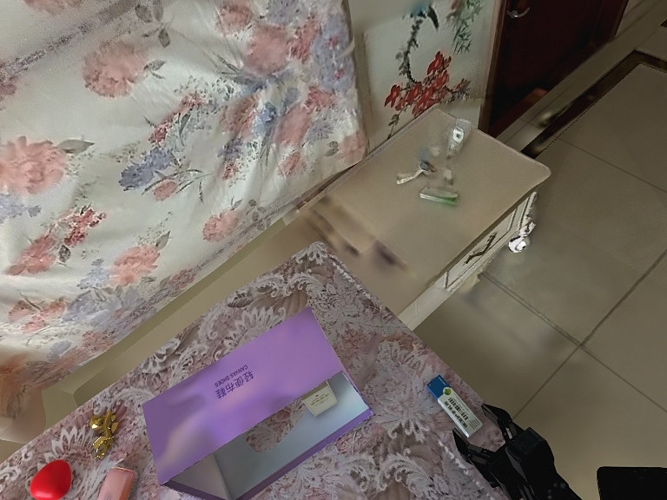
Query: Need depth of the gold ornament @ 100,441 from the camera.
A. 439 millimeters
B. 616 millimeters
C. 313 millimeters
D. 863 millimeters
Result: D. 863 millimeters
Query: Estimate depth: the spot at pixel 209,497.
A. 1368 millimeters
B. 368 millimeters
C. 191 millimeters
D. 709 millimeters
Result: D. 709 millimeters
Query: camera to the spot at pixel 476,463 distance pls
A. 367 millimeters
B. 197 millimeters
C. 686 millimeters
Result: C. 686 millimeters
